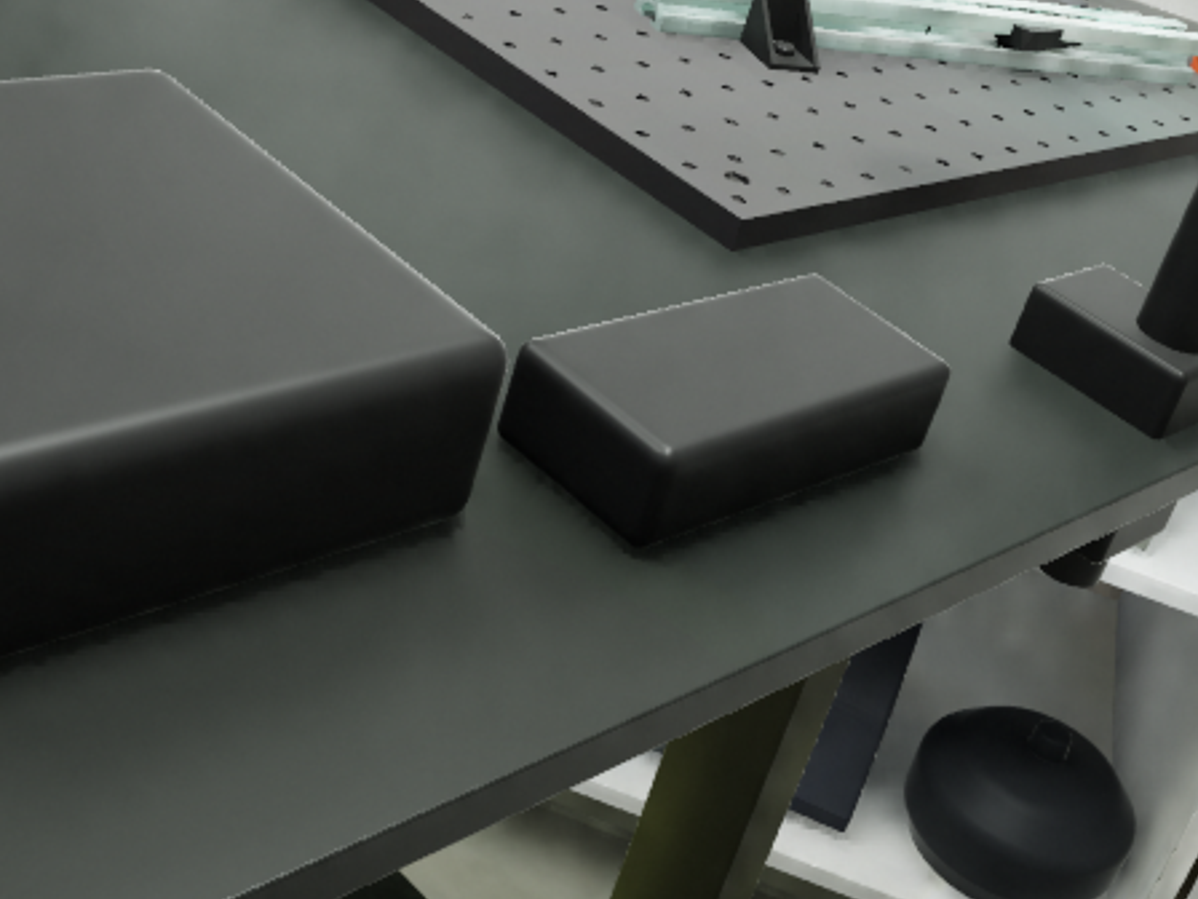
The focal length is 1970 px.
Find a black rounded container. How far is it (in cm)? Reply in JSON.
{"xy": [990, 777], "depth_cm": 169.3}
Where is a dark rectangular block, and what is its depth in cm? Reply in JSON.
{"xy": [707, 429], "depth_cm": 51.6}
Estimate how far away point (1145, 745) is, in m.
1.838
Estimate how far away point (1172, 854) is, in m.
1.612
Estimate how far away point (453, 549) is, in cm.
49.4
